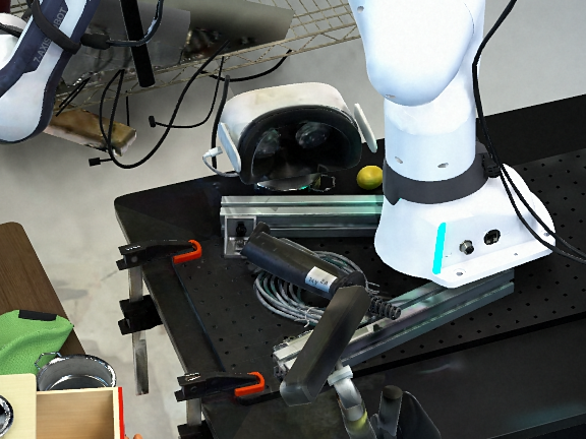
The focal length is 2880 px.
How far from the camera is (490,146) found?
11.423ft

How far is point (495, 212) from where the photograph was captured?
138.58 inches

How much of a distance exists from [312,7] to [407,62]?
2104 millimetres

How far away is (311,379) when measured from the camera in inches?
120.83

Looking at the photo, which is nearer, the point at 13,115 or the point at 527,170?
the point at 13,115

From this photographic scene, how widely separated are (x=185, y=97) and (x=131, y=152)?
185 millimetres

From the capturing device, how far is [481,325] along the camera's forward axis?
3.548m

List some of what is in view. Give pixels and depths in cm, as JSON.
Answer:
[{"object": "headset", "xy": [315, 114], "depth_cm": 366.2}]

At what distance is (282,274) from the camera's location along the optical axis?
140.82 inches

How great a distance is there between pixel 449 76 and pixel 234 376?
1.498 feet

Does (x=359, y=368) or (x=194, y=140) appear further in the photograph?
(x=194, y=140)

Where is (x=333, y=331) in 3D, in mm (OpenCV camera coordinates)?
(44, 122, 3116)

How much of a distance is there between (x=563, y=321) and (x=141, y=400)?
1147mm

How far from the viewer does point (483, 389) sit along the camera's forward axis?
3.476 metres

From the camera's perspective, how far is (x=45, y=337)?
11.624 feet

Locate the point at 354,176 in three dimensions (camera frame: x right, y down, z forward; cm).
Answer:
(8.1, -5.7, 380.4)

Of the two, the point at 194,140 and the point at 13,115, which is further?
the point at 194,140

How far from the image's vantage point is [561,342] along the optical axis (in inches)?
139.19
